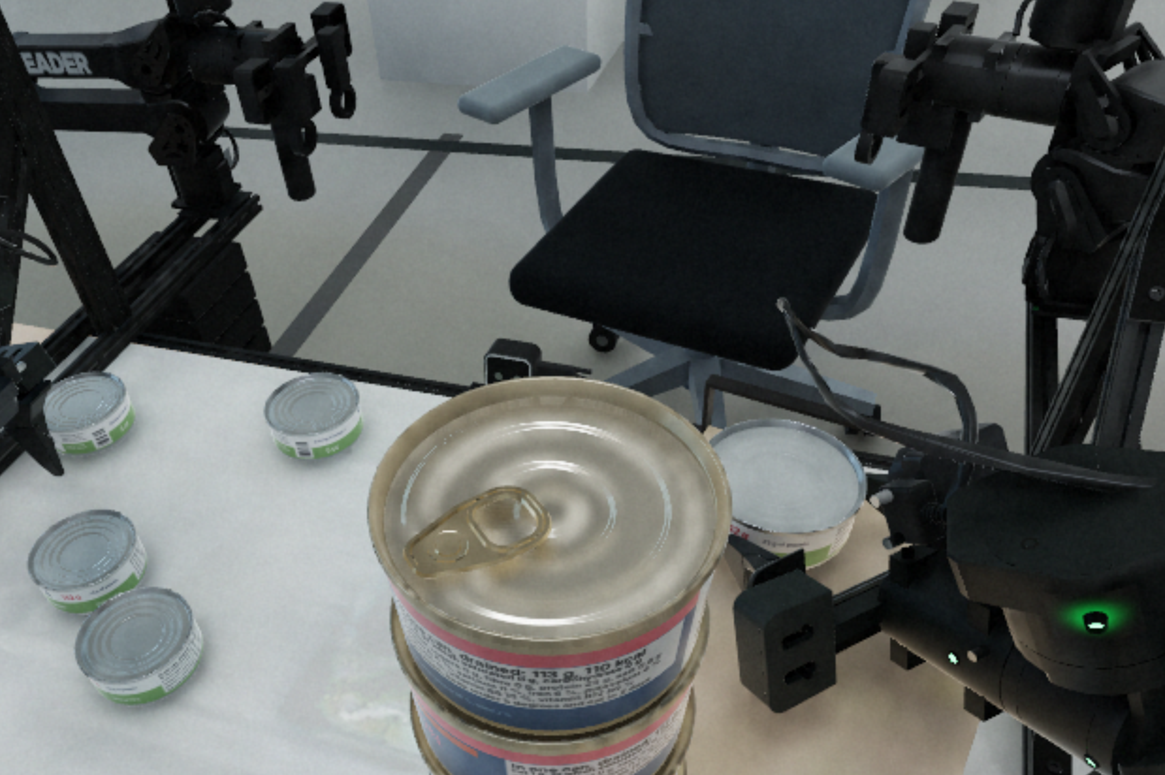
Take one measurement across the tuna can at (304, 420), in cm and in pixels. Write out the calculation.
True size ≈ 8.1 cm
Edge pixels: (271, 431), (359, 402)
Size in the image = sqrt((359 - 271)^2 + (431 - 402)^2) = 93 px
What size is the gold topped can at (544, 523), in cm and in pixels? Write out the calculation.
True size ≈ 9.3 cm
Edge pixels: (483, 721), (590, 380)
Size in the image = sqrt((590 - 483)^2 + (721 - 380)^2) = 357 px
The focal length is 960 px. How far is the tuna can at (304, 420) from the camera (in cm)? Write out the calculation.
Depth = focal length * true size / size in the image = 960 * 8.1 / 93 = 83.6 cm
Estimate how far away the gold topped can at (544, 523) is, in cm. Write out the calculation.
Depth = focal length * true size / size in the image = 960 * 9.3 / 357 = 25.0 cm
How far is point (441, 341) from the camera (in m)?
2.29
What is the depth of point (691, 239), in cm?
160.2
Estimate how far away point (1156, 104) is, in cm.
70.0
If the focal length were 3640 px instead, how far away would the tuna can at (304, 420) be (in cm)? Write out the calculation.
Depth = focal length * true size / size in the image = 3640 * 8.1 / 93 = 317.0 cm
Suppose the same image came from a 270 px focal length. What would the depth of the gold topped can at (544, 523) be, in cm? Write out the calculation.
Depth = focal length * true size / size in the image = 270 * 9.3 / 357 = 7.0 cm
